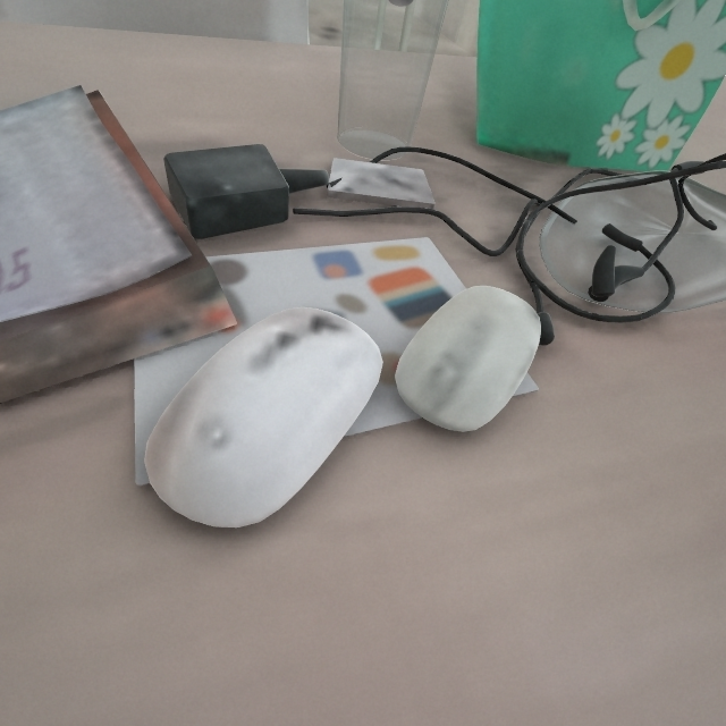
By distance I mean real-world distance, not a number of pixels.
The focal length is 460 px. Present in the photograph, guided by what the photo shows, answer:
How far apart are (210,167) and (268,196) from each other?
45mm

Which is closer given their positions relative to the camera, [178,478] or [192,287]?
[178,478]

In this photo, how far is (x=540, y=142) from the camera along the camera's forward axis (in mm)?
457

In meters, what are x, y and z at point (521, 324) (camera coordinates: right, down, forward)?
(0.083, -0.020, 0.243)

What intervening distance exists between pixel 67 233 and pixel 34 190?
0.040 m

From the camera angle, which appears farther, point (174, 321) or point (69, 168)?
point (69, 168)

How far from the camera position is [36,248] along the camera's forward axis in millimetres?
237

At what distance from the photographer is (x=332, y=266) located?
0.304 metres

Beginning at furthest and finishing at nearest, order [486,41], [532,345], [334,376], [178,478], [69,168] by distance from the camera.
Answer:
1. [486,41]
2. [69,168]
3. [532,345]
4. [334,376]
5. [178,478]

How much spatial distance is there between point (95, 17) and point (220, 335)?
68.1cm

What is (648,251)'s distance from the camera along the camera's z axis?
35.8cm

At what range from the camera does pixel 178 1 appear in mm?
666

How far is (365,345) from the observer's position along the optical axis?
0.222 m

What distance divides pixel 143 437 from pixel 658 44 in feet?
1.695

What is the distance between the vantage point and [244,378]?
0.192 m

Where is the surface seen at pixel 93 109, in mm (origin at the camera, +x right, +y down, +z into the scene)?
(-171, -161, 295)

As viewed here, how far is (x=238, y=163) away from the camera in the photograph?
32.3 centimetres
